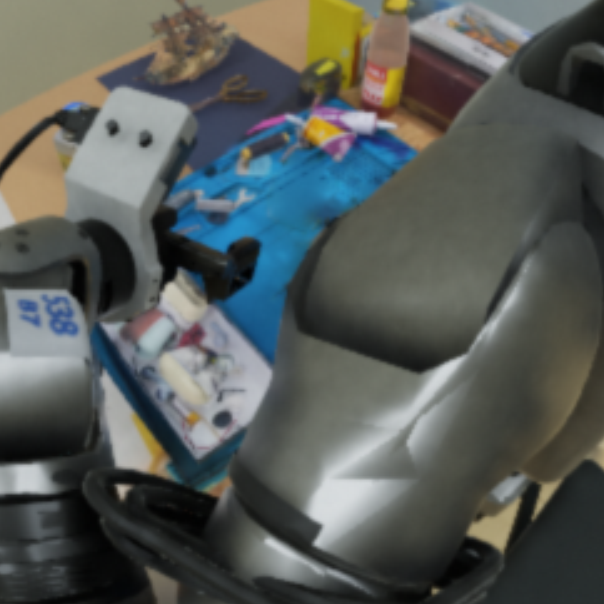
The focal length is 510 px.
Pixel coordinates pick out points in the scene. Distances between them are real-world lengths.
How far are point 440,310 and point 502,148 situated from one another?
56 mm

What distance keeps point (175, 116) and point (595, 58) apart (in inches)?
7.03

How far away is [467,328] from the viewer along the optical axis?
0.349 ft

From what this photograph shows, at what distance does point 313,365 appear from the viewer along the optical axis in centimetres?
12.3

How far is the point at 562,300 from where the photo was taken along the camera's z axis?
0.11 metres

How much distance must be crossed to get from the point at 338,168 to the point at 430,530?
0.52m

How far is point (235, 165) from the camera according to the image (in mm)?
576

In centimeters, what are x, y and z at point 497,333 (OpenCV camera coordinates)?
(4.0, 0.7, 9.8)

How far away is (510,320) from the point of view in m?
0.10

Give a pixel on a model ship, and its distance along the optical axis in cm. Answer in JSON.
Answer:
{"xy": [165, 61], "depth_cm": 62.7}

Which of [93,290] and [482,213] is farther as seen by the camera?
[93,290]

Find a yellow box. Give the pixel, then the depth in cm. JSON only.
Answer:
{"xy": [333, 21], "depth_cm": 60.4}

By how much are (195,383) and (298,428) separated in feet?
1.01

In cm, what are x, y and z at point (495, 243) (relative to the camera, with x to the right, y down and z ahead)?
(4.5, -1.3, 11.0)

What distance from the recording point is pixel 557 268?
0.344 ft

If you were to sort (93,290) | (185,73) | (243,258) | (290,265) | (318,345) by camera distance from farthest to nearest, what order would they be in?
(185,73) → (290,265) → (243,258) → (93,290) → (318,345)

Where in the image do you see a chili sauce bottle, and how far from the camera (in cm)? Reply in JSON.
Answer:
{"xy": [383, 68], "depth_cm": 57.4}

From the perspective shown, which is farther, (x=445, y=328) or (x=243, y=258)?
(x=243, y=258)

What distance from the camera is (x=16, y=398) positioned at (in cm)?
12.6

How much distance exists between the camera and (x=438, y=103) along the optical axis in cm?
60.8
